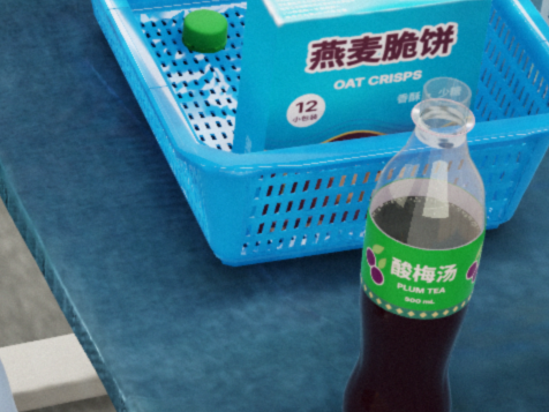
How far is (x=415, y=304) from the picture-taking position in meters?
1.398

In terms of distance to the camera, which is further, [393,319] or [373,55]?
[373,55]

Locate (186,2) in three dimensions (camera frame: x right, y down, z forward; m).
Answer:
(-0.061, -0.139, 1.812)

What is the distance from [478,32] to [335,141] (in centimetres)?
10.7

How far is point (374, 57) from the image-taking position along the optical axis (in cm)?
155.7

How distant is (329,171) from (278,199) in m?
0.034

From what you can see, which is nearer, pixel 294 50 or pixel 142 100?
pixel 294 50

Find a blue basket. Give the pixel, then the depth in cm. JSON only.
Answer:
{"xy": [210, 195], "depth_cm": 155.1}

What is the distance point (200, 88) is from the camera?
173.6 centimetres

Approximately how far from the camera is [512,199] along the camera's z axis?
1629mm

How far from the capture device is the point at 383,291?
4.599 ft

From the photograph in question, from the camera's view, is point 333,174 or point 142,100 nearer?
point 333,174

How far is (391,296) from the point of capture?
1.400 meters

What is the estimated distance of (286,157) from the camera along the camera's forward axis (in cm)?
151.6

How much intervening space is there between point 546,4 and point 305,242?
0.251m

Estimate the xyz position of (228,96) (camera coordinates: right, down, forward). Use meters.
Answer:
(-0.030, -0.072, 1.732)

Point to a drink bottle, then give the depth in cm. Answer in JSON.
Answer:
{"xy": [437, 263], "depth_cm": 138.1}

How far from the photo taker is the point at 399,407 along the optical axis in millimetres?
1449

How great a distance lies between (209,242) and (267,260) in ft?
0.125
